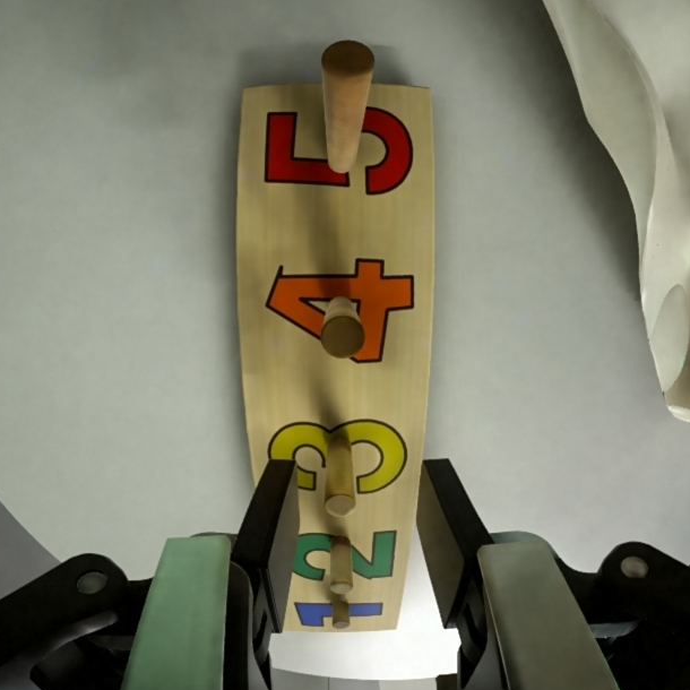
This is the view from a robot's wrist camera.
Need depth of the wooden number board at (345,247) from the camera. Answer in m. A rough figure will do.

0.09

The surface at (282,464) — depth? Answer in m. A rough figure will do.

0.08

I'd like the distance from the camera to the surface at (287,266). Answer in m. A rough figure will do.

0.09

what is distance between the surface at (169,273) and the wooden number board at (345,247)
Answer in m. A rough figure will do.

0.06

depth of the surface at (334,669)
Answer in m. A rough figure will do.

0.16

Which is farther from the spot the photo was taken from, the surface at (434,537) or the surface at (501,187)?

surface at (501,187)

